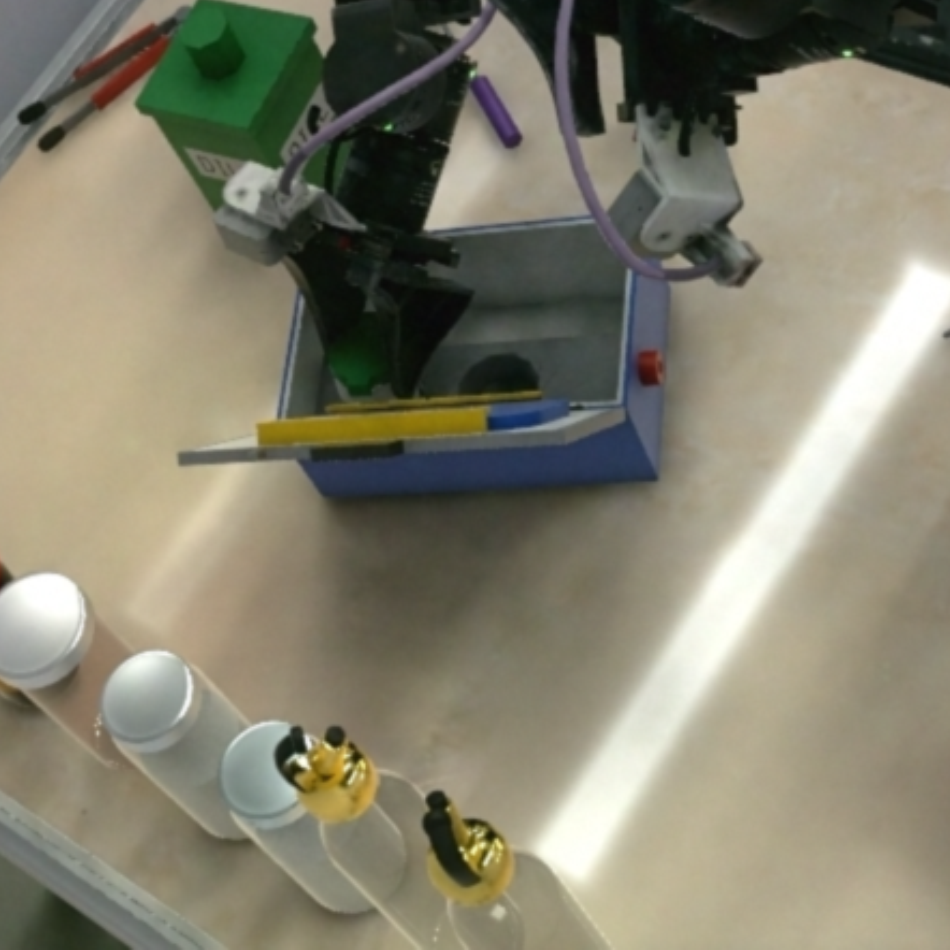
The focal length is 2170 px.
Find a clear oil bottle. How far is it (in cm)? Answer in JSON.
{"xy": [510, 895], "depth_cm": 98.8}
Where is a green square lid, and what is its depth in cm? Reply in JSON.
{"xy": [241, 52], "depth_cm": 143.1}
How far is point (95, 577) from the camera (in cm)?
143.4
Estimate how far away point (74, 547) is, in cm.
145.2
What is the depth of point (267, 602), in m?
1.376
